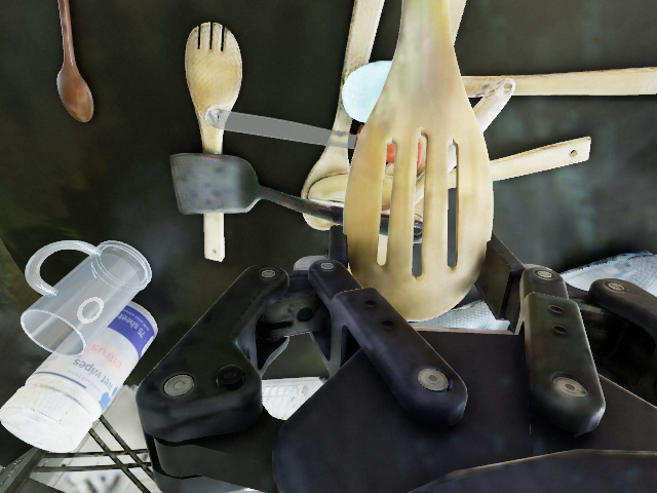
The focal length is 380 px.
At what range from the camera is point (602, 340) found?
11.6 cm

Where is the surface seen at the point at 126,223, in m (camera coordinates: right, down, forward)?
(-0.294, -0.034, 0.552)

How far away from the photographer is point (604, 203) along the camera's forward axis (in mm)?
422

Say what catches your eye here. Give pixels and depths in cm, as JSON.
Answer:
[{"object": "wooden fork", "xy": [204, 85], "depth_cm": 41.3}, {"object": "light wooden slotted spoon", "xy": [429, 101], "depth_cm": 14.6}, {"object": "black spatula", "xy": [195, 181], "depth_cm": 46.7}, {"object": "clear glass mug", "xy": [94, 293], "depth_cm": 50.0}]

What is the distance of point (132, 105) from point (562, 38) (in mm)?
457

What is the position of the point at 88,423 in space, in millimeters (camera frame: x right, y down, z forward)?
(-332, 245, 525)

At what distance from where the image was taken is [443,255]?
5.70 inches

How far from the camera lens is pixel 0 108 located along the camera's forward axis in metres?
0.480

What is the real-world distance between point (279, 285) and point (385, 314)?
0.117 ft

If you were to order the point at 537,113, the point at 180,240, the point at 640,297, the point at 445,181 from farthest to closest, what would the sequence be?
the point at 180,240 > the point at 537,113 > the point at 445,181 > the point at 640,297

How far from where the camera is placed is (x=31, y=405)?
0.479 metres

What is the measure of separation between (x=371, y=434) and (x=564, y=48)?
1.351 feet

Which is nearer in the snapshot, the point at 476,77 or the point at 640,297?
the point at 640,297

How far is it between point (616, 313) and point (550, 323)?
37 mm

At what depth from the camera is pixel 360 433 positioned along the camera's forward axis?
0.068 m

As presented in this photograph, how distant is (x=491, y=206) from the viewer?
14.9cm

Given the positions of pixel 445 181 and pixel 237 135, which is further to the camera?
pixel 237 135

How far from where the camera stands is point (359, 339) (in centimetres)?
8.7
